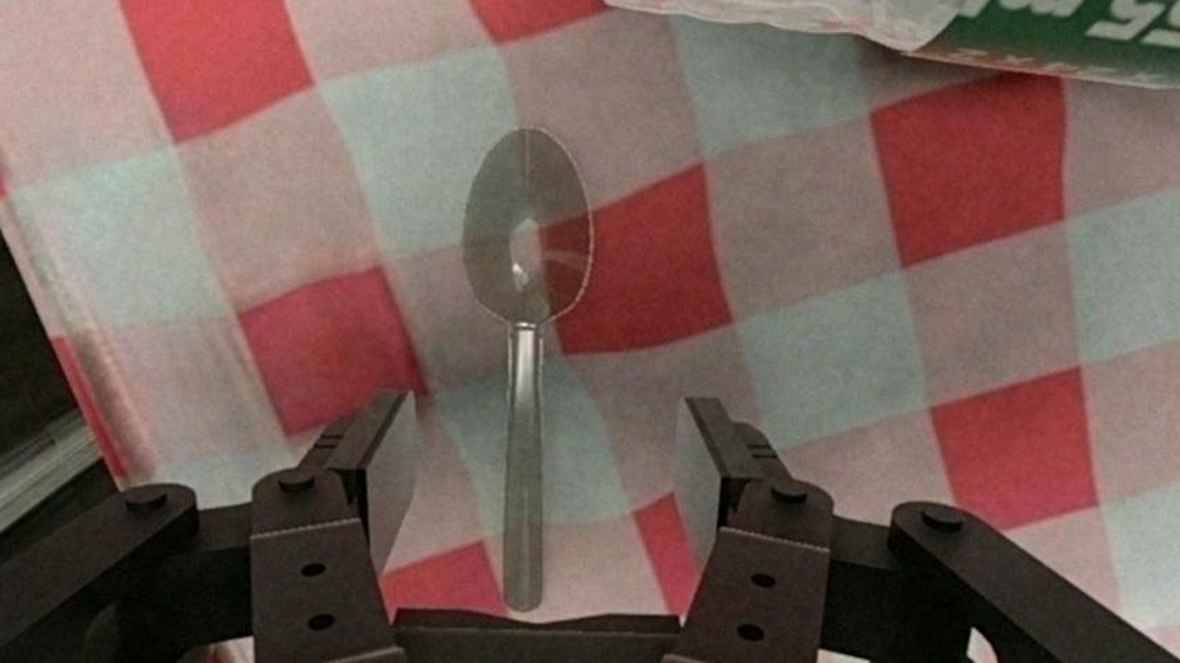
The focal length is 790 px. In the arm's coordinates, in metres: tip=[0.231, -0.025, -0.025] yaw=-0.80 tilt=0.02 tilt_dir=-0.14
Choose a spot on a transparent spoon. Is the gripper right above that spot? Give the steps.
Transparent spoon: pixel (499, 186)
Where the gripper would land: (545, 371)
Offset right in the picture ≈ -0.011 m
Offset up in the picture ≈ 0.046 m
Picture right, in the arm's axes = (cos(yaw), sin(yaw)) = (cos(-0.80), sin(-0.80)) = (0.697, -0.717)
Picture up, in the arm's axes = (-sin(yaw), cos(yaw)) = (0.717, 0.697)
Move = offset right · picture right + offset up · picture up = -0.011 · (0.697, -0.717) + 0.046 · (0.717, 0.697) = (0.025, 0.040) m
New position = tip + move = (0.231, -0.025) + (0.025, 0.040) = (0.256, 0.015) m
Distance to move = √(0.025² + 0.040²) = 0.047 m
Lined up (within 0.02 m)? 0.047 ≥ 0.02, so no
